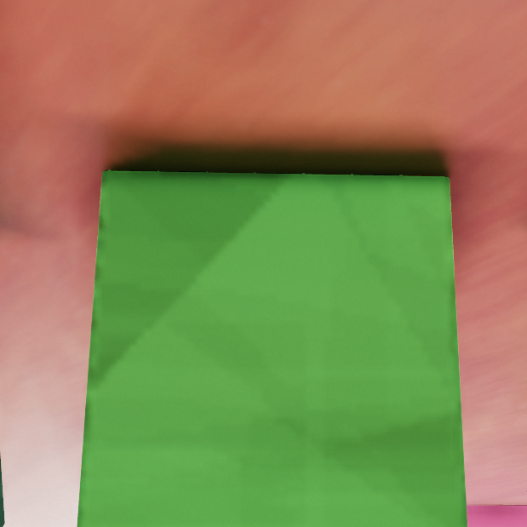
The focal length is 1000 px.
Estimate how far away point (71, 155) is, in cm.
8.7
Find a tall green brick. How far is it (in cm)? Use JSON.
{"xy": [333, 352], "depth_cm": 8.5}
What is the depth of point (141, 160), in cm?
8.8
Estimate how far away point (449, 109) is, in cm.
8.0
